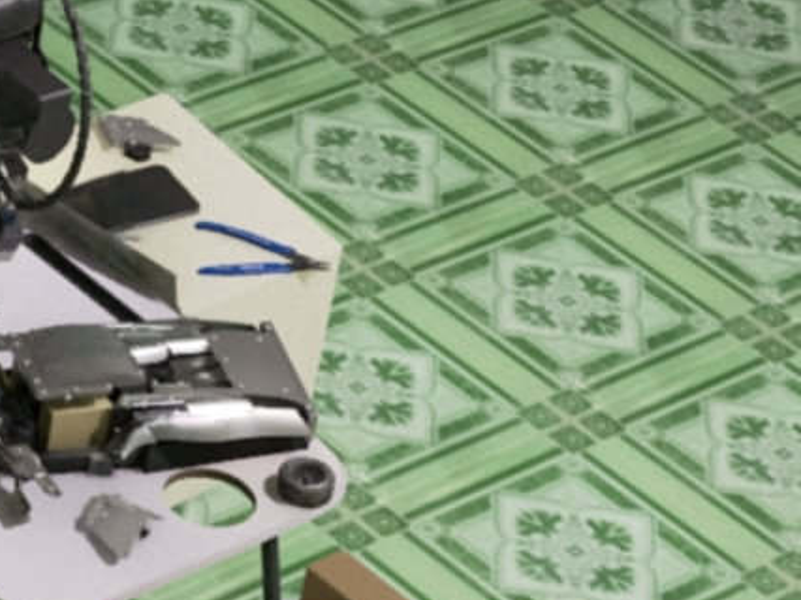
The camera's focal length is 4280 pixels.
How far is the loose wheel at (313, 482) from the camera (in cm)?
361.6
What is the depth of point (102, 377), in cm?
359.4
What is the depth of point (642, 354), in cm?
436.0
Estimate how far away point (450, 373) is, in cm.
428.0
